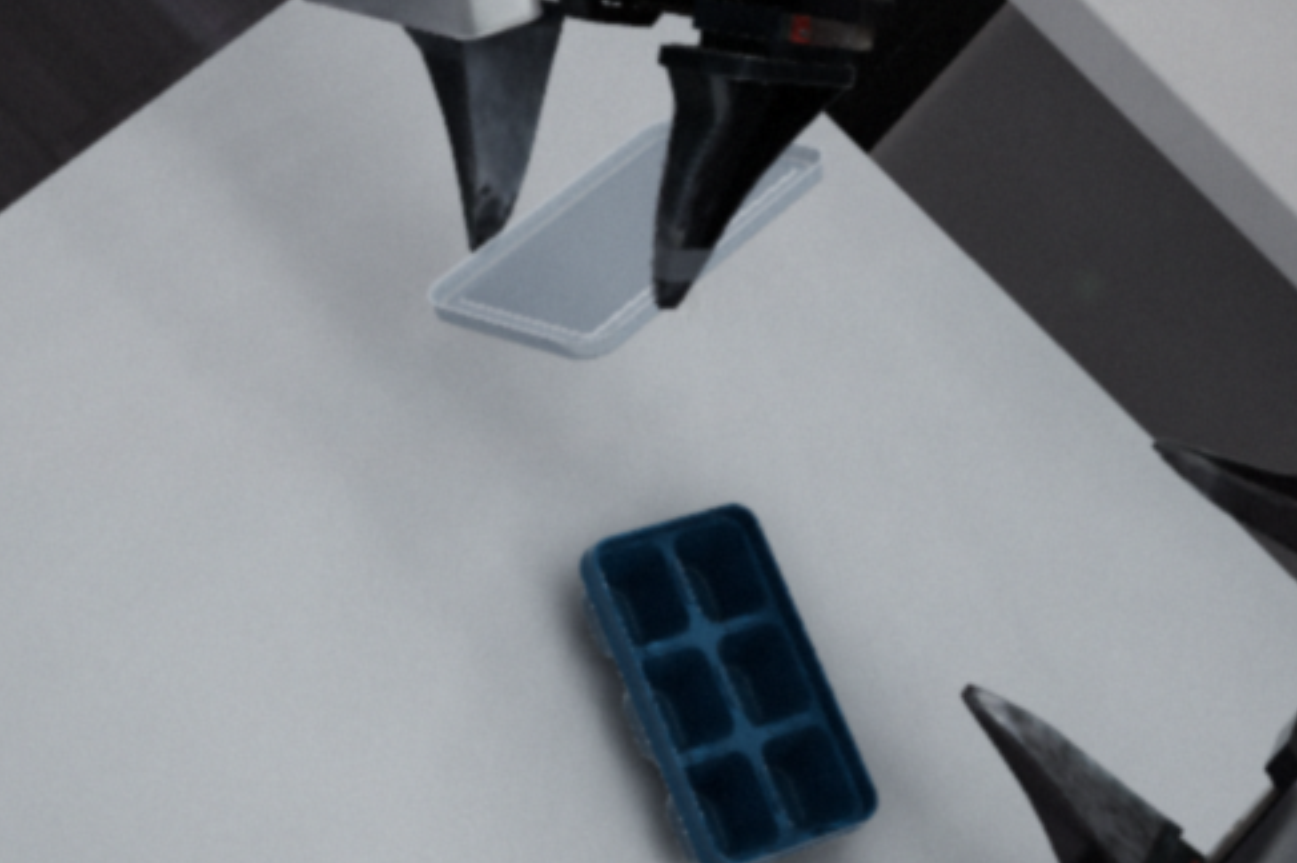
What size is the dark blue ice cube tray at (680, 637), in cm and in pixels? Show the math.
Actual span ≈ 11.4 cm
Opposite edges: (657, 525), (793, 854)
Span in pixels = sqrt((793 - 657)^2 + (854 - 525)^2) = 356 px
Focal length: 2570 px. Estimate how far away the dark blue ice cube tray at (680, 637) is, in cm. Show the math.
Distance from the camera = focal length * actual span / span in pixels = 2570 * 11.4 / 356 = 82.3 cm
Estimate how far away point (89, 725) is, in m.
0.754
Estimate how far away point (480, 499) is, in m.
0.837
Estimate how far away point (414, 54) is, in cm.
90.0
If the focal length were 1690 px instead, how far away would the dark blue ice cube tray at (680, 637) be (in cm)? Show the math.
Distance from the camera = focal length * actual span / span in pixels = 1690 * 11.4 / 356 = 54.1 cm
